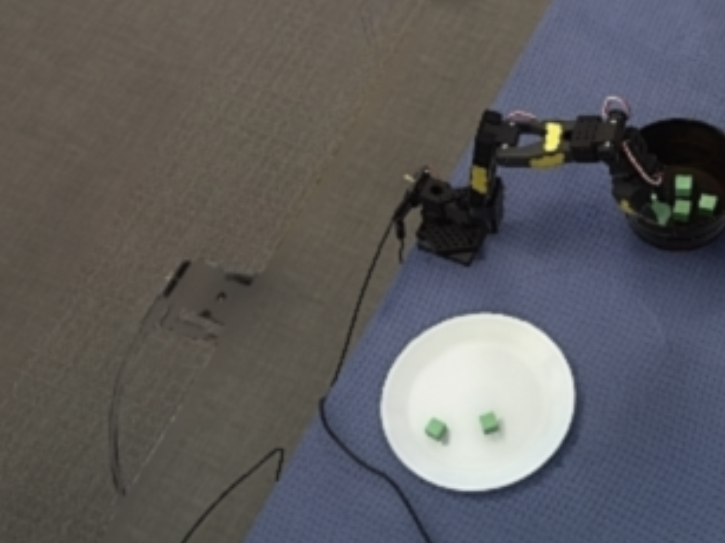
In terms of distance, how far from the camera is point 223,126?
3019 millimetres

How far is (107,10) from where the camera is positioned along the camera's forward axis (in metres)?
3.240

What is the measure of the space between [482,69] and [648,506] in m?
1.472

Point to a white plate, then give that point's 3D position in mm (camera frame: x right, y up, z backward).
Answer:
(530, 407), at (213, -173, -1777)

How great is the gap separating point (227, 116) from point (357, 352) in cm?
127.4

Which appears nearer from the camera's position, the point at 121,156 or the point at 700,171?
the point at 700,171

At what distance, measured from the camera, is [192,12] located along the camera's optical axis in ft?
10.471

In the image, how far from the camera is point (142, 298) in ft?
9.330

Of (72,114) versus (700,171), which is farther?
(72,114)

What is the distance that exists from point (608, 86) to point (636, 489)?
615 millimetres

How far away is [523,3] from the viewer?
9.964 feet

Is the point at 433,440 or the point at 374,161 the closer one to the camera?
the point at 433,440

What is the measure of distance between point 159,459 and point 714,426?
4.118 feet

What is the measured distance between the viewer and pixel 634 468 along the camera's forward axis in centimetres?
171.2

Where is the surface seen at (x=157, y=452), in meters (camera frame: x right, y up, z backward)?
(-0.380, -0.336, -2.671)

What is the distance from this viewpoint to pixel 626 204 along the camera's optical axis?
1.680m

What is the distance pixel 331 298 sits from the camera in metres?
2.763

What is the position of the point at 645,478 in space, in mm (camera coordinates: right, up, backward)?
(348, -255, -1703)
